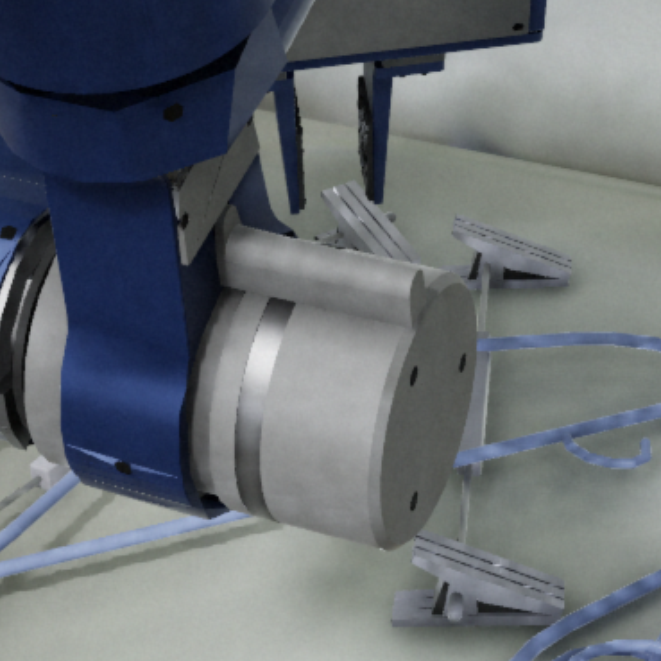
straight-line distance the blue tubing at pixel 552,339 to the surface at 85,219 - 474 mm
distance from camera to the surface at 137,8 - 455 mm
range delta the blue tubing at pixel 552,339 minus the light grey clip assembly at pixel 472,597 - 144 mm
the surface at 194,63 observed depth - 469 mm
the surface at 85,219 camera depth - 516 mm
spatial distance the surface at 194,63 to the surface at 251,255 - 69 mm
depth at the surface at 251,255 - 528 mm
